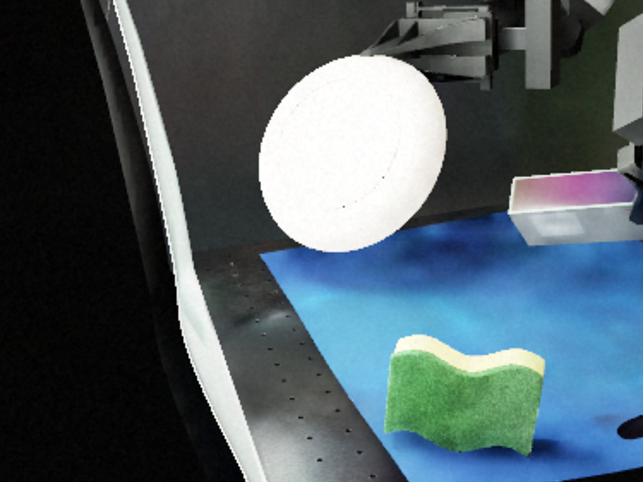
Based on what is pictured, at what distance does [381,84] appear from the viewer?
866 mm

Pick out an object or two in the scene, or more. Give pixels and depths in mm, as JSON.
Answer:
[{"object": "purple box", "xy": [580, 220], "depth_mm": 821}, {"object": "white plate", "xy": [324, 150], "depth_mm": 878}]

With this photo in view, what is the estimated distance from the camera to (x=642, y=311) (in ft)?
2.779

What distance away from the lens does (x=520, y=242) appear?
3.330 ft

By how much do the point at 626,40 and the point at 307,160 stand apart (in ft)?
1.039

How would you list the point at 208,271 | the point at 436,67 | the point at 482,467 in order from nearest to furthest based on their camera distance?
the point at 482,467 < the point at 436,67 < the point at 208,271

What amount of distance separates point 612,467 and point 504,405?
8.3 centimetres

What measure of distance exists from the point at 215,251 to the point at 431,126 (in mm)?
331

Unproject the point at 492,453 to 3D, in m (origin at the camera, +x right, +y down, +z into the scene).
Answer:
(0.121, 0.150, 0.658)

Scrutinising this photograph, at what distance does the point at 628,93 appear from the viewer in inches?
25.67

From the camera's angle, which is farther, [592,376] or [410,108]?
[410,108]

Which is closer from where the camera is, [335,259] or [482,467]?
[482,467]

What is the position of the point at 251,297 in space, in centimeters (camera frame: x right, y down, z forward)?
(-7.1, 5.7, 93.5)

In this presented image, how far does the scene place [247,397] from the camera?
2.476ft

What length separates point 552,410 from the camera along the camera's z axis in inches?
27.74

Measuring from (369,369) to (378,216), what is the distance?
0.468 feet

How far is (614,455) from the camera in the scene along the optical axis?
0.648 m

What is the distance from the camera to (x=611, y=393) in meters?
0.722
